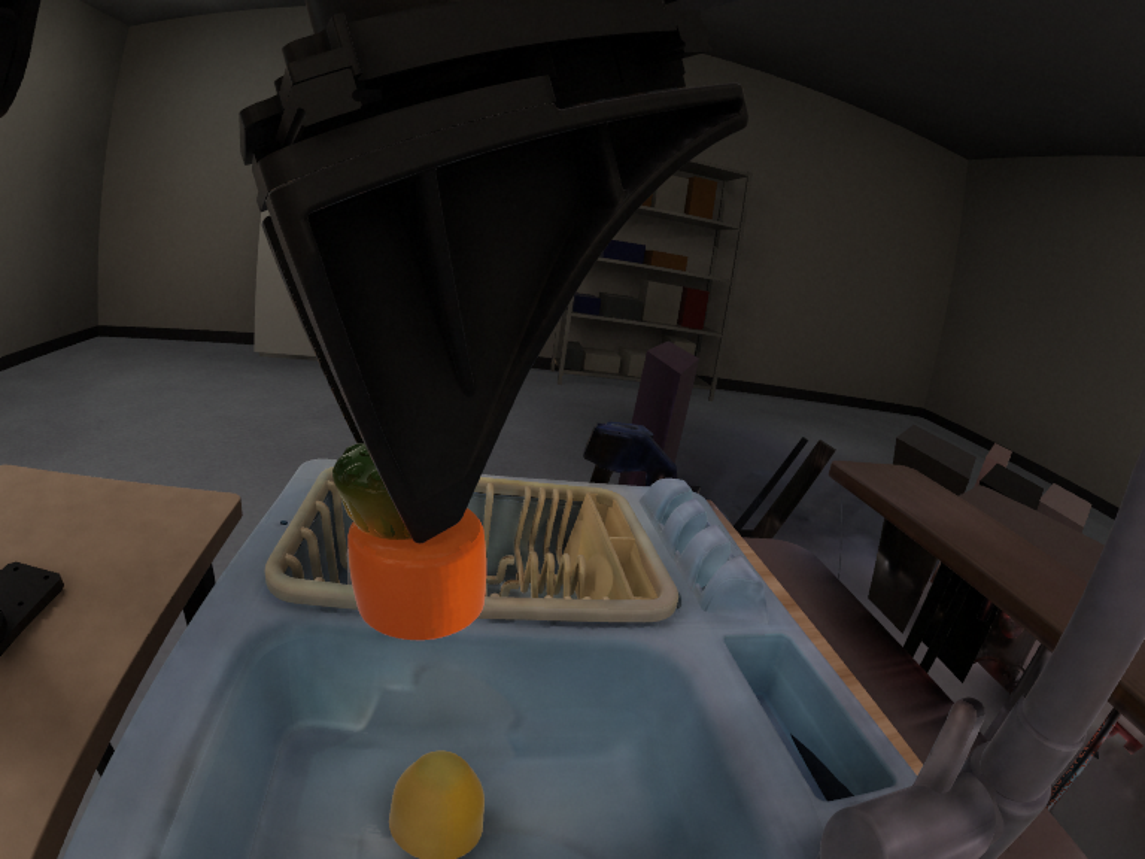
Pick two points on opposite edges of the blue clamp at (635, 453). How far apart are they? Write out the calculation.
Real span ~ 8.2 cm
Edges: (582, 452), (667, 455)
Apparent span = sqrt((667 - 582)**2 + (455 - 452)**2) = 85 px
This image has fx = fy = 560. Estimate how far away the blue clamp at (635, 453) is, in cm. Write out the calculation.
Distance = focal length * real span / apparent span = 560 * 8.2 / 85 = 54.0 cm
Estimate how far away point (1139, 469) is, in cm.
7.1
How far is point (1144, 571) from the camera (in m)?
0.07
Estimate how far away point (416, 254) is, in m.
0.10
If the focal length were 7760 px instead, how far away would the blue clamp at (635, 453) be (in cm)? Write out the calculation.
Distance = focal length * real span / apparent span = 7760 * 8.2 / 85 = 748.6 cm
